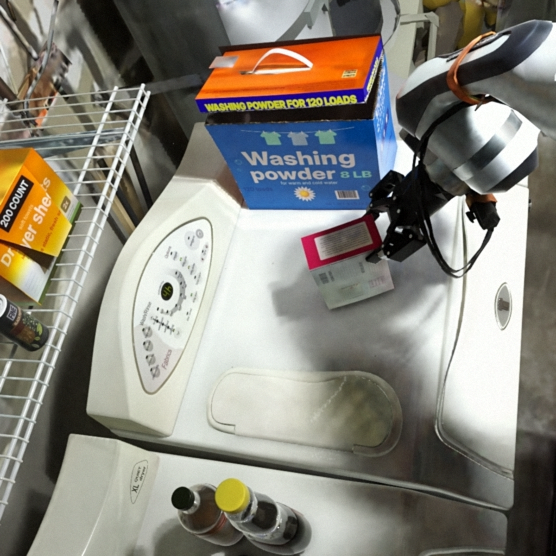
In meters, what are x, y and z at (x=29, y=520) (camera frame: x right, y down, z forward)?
(-0.511, 0.499, 1.251)

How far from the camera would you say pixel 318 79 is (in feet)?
3.179

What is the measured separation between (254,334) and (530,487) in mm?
1063

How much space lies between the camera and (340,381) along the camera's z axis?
0.995 meters

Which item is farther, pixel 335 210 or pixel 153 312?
pixel 335 210

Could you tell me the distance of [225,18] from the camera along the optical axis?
4.099ft

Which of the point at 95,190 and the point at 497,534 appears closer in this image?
the point at 497,534

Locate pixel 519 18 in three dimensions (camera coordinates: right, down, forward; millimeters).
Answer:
(923, -991, 2329)

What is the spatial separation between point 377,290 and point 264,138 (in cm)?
32.9

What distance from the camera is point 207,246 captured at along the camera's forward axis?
1.177 metres

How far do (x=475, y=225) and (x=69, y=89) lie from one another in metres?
0.932

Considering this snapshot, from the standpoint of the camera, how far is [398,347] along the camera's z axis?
101.9cm

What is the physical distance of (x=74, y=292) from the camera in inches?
54.45

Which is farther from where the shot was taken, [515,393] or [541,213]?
[541,213]

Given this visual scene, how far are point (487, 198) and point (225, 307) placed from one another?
0.515 m

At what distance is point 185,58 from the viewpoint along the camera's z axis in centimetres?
134.2

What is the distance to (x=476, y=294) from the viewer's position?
106.5 centimetres
